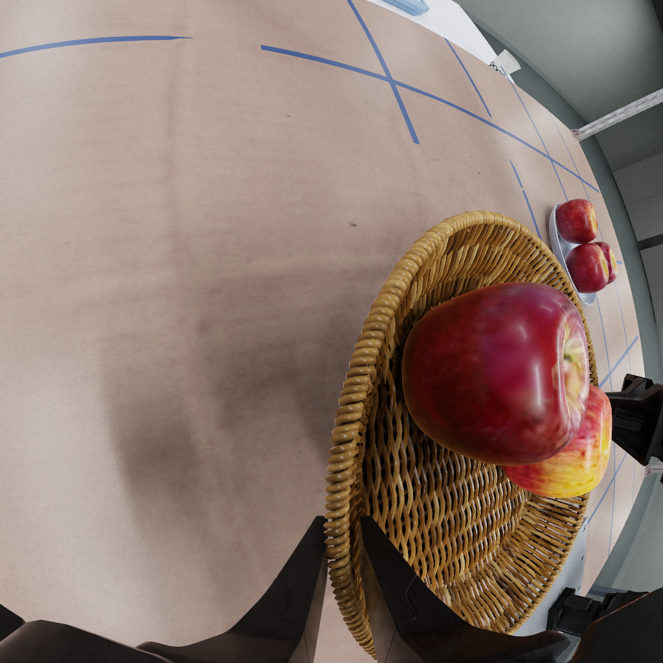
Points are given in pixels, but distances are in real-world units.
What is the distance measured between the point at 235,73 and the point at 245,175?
0.117 meters

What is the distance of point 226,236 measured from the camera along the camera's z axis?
21.1cm

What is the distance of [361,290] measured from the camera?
257 mm

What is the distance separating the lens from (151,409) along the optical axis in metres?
0.172

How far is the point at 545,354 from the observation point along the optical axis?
9.0 cm

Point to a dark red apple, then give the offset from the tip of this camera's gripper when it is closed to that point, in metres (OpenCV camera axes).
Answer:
(503, 408), offset (0.050, -0.045, -0.012)

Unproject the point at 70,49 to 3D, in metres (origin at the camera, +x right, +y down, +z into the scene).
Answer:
(-0.222, -0.240, 0.158)

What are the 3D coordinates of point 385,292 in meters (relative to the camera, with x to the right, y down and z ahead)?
(0.017, -0.012, 0.107)

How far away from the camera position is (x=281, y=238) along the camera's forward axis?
23.1 cm

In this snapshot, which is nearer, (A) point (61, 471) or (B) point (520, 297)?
(B) point (520, 297)

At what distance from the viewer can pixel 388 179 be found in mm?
294

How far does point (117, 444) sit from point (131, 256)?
0.111 metres

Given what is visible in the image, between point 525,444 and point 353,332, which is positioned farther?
point 353,332

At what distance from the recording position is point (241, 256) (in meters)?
0.214

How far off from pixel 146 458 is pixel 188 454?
0.025m

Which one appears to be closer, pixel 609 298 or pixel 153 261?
pixel 153 261

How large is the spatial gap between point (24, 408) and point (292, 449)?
0.551ft

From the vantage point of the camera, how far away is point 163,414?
17.6 cm
